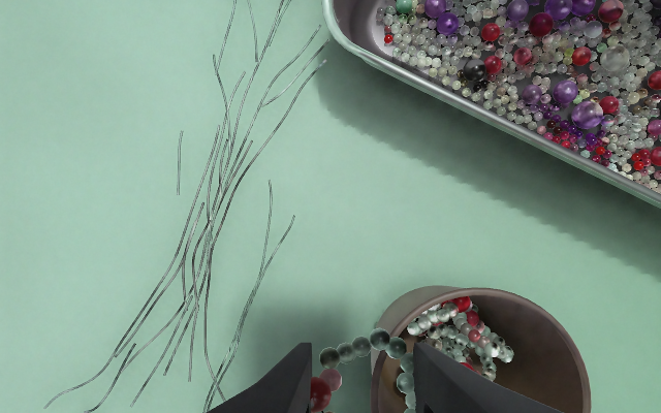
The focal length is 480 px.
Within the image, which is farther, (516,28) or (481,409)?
(516,28)

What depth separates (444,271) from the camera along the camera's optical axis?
209mm

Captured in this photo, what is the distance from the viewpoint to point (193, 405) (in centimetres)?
20.5

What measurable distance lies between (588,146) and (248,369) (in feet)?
0.577

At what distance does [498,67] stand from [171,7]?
147 mm

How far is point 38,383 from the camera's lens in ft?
0.674

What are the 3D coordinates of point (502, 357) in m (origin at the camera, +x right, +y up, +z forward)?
(0.062, -0.055, 0.172)

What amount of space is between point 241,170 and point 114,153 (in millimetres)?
57

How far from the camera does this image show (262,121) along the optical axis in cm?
21.2

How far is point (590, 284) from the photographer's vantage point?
0.209 metres

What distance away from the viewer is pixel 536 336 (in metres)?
0.160

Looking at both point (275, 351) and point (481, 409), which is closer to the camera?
point (481, 409)

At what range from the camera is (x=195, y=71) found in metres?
0.213

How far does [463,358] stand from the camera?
183 mm

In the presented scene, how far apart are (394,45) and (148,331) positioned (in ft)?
0.543

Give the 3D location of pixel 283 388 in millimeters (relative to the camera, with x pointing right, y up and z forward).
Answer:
(-7, -29, 76)
